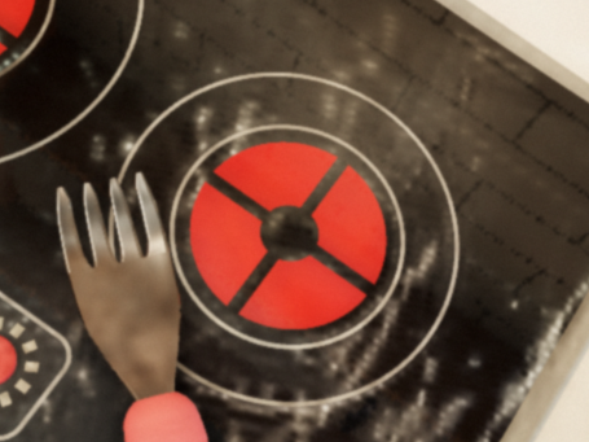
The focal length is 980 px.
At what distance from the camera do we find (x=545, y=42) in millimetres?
292

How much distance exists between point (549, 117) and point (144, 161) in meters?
0.114

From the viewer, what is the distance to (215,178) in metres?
0.257

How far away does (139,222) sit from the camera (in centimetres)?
24.9

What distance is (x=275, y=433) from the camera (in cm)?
23.5

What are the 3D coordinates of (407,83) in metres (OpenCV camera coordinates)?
(0.031, -0.038, 0.275)

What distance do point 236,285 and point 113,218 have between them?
0.116 feet

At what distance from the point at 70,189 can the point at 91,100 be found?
0.026 meters

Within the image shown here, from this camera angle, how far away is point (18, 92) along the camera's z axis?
0.257 metres

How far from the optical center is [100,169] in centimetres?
25.3

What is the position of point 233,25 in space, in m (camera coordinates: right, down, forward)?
(-0.017, -0.054, 0.273)

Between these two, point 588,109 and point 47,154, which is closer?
point 47,154

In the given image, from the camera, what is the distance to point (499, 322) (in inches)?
10.02

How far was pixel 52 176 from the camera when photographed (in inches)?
9.84

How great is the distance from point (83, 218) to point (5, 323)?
0.032 meters

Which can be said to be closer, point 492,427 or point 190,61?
point 492,427

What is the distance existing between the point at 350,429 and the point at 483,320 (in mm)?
46

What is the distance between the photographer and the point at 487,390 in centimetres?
24.7

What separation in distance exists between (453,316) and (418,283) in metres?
0.013

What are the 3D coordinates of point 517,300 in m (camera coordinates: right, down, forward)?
(0.059, 0.021, 0.257)

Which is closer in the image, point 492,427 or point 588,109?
point 492,427
